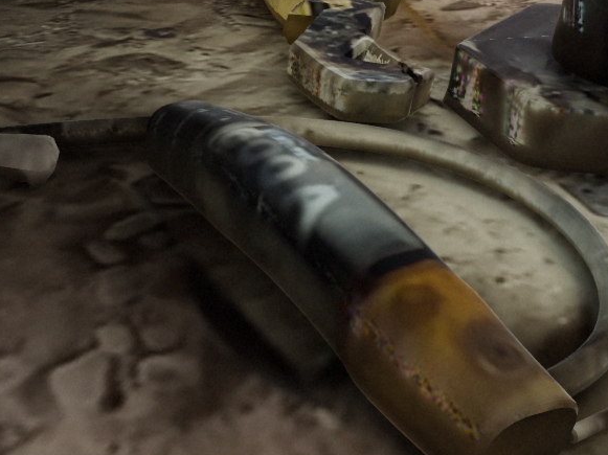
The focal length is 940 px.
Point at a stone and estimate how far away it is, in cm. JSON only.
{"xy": [15, 156], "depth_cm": 31.2}
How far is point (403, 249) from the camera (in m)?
0.23
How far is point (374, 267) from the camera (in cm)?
22.4
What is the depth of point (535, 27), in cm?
41.4
